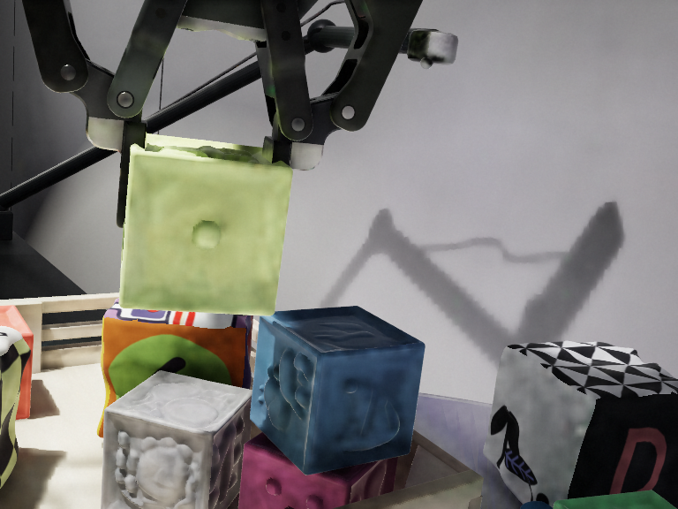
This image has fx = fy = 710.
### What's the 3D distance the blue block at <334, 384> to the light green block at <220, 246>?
Close to 3.2 inches.

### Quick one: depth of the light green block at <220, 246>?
9.6 inches, roughly.

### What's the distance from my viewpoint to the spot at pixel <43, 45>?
Its depth is about 8.9 inches.

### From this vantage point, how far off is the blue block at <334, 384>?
Estimated at 11.4 inches.

